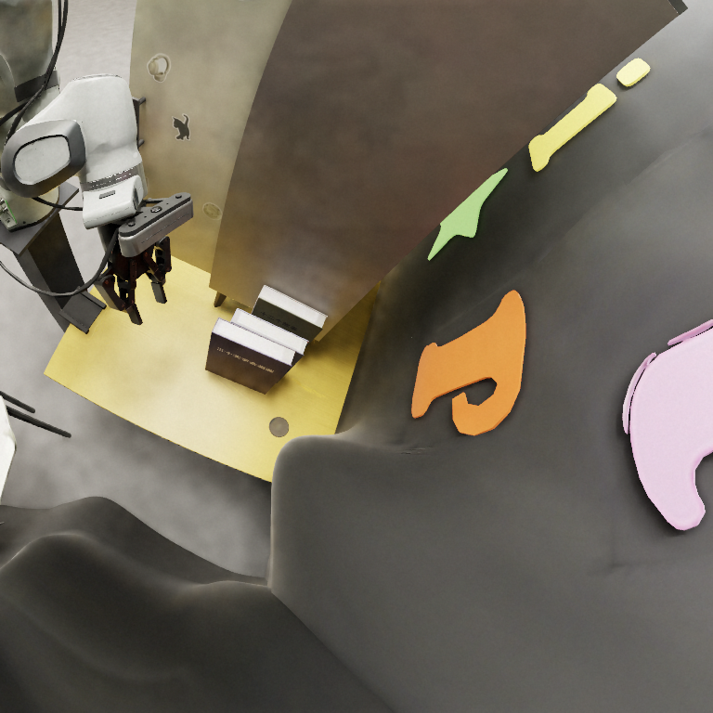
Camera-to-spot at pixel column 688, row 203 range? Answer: 0.230 meters
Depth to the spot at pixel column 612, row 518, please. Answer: 0.265 meters
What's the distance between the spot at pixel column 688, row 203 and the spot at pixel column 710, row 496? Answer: 0.276 meters
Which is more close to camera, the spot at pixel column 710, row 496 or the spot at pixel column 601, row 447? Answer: The spot at pixel column 710, row 496
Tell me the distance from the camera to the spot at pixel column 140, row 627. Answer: 0.438 meters
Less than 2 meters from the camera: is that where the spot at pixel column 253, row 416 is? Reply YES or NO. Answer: YES
